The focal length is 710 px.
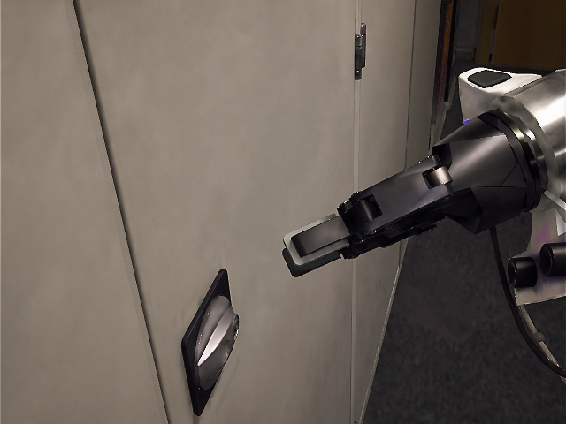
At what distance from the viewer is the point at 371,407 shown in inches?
67.82

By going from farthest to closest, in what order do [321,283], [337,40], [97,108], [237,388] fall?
[321,283]
[337,40]
[237,388]
[97,108]

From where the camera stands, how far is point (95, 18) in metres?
0.343

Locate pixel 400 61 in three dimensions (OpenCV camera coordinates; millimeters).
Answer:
(245, -316, 1484)

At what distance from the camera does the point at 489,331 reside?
1.904 meters

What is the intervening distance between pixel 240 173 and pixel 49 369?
27.9cm

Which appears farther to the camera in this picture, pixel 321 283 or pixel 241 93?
pixel 321 283

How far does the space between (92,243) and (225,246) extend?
0.215m

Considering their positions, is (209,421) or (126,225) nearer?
(126,225)

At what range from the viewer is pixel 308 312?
3.016ft

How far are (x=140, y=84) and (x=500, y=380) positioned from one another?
5.205ft

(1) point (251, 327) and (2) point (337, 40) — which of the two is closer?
(1) point (251, 327)

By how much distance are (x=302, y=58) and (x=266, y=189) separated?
0.152 metres

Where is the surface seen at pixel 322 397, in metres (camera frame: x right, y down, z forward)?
(0.061, 0.291, 1.106)

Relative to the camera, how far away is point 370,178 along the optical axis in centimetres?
130.5

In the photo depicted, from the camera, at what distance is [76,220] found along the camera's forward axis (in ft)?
1.143

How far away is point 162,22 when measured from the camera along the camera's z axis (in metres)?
0.413

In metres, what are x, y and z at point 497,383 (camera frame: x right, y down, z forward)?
(0.533, 0.428, 1.762)

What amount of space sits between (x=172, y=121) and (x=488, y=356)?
157.4 centimetres

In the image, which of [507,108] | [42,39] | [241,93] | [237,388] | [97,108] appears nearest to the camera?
[42,39]

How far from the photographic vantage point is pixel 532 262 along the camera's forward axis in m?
0.497

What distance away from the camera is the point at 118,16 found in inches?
14.33

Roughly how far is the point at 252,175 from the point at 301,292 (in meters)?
0.283
